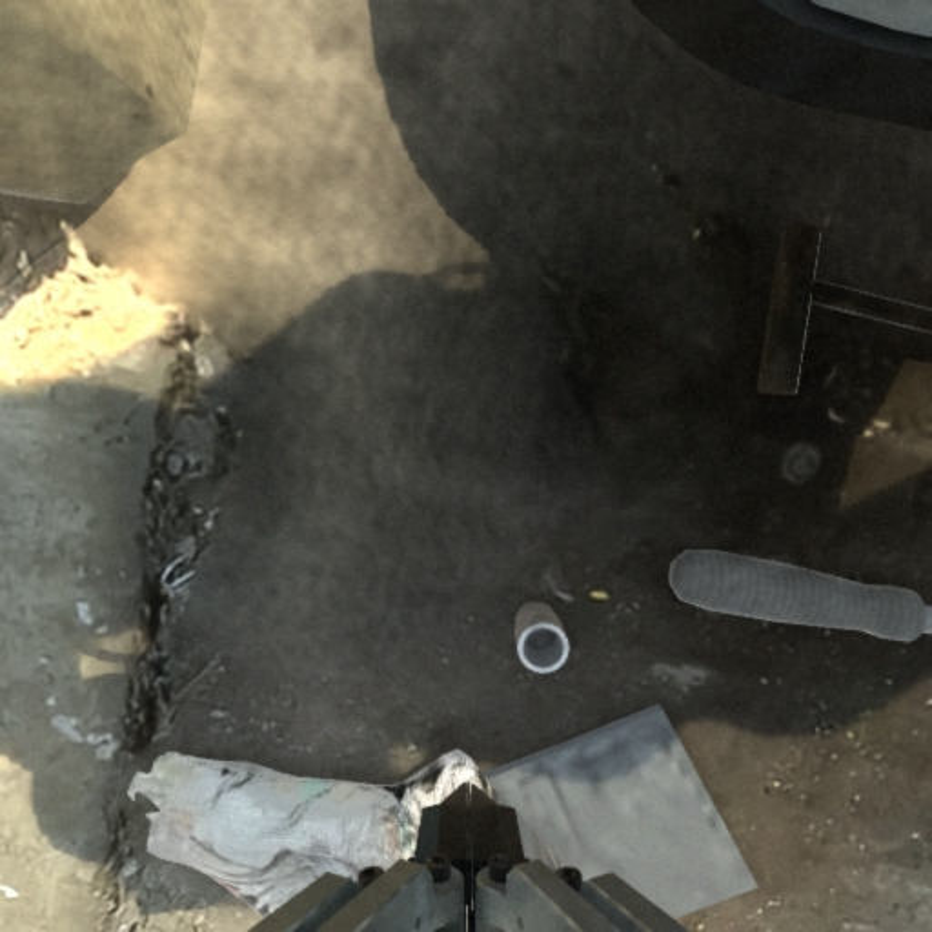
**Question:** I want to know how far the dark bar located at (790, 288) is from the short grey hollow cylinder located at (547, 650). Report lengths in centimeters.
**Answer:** 23.2

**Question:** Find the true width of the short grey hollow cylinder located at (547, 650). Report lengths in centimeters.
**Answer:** 2.5

